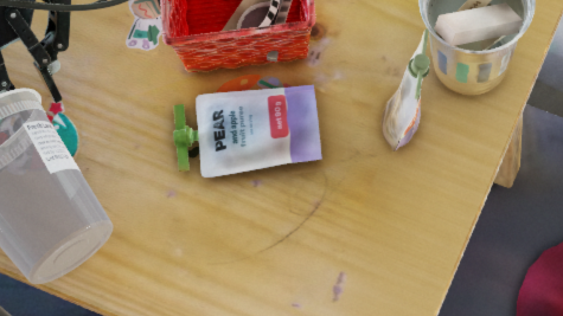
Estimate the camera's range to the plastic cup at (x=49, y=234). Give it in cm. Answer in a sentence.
It's about 146 centimeters away.
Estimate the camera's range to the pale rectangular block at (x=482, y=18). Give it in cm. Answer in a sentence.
It's about 148 centimeters away.
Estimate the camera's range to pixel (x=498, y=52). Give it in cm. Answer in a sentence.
It's about 149 centimeters away.
